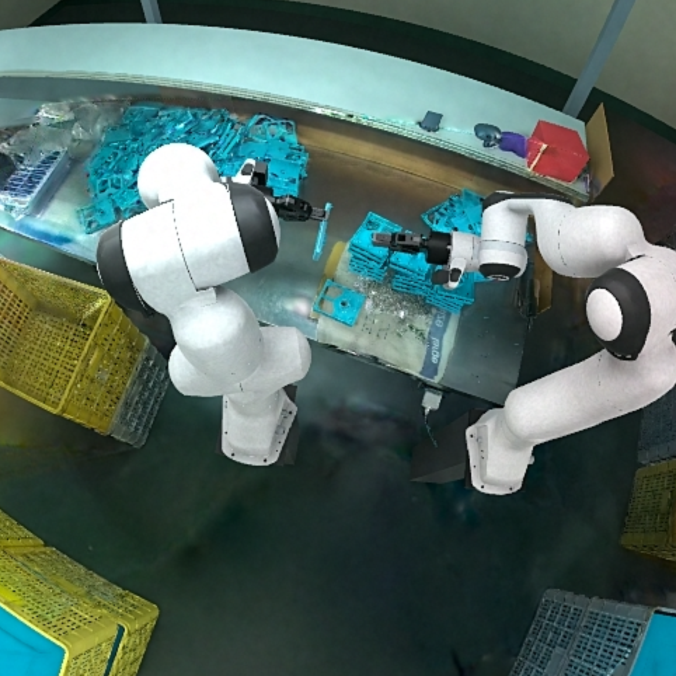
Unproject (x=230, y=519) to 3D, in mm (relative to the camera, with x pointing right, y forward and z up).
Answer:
(-426, 1662, -741)

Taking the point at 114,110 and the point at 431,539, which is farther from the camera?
the point at 431,539

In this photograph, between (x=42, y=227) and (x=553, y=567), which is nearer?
(x=42, y=227)

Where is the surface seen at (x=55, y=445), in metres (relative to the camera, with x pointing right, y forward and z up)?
(-1.283, 1.702, -0.505)

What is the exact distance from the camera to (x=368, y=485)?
175.2cm

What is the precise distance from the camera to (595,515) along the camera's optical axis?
5.677 ft

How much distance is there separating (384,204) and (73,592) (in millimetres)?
1718

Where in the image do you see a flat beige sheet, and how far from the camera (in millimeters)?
[358, 341], 1152 millimeters

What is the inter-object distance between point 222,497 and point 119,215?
3.794 feet

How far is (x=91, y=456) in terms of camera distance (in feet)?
5.59

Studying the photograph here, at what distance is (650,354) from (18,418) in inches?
91.95

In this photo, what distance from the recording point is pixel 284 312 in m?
1.19

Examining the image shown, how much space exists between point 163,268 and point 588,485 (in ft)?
6.77

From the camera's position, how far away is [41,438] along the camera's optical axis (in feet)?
5.60

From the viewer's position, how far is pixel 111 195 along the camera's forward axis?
126.8cm

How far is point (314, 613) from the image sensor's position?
5.050ft

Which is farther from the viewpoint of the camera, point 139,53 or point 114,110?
point 114,110

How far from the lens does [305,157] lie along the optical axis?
1.41 meters

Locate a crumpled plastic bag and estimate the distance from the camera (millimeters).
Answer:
[90, 128], 1369 millimeters
